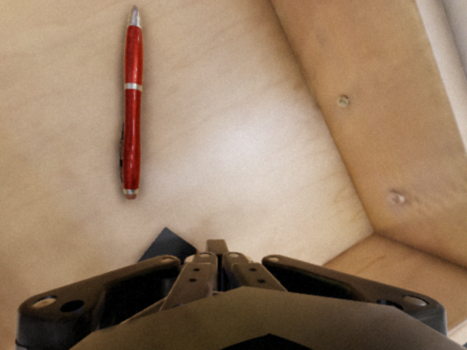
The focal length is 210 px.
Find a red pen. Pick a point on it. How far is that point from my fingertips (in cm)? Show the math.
Where the fingertips would meet: at (215, 254), depth ~ 14.9 cm
Red pen: at (134, 157), depth ~ 14.9 cm
Forward = object depth - fingertip depth = 14.9 - 14.9 = 0.0 cm
Right of the fingertips ~ -5.7 cm
Down from the fingertips ~ -6.8 cm
Straight-line distance = sqrt(forward**2 + right**2 + down**2) = sqrt(0.0**2 + (-5.7)**2 + (-6.8)**2) = 8.9 cm
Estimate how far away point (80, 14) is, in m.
0.15
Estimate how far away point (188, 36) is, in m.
0.16
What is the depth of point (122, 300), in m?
0.08
